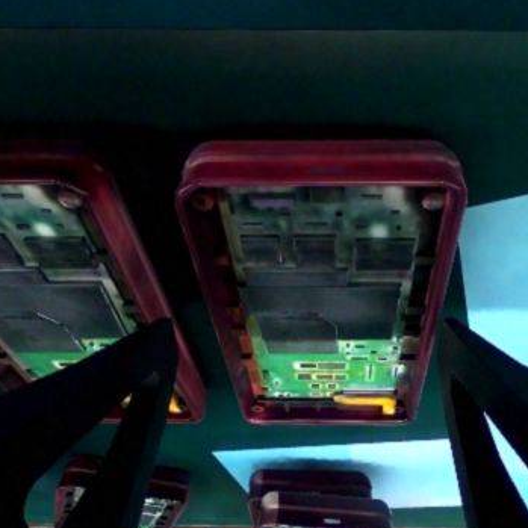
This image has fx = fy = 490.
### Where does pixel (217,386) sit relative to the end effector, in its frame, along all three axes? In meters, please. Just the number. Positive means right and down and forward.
-0.036, +0.047, +0.029

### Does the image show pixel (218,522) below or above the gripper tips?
below

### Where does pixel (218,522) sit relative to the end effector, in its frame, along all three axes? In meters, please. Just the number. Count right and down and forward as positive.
-0.064, +0.210, +0.077

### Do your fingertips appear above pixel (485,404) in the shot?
yes

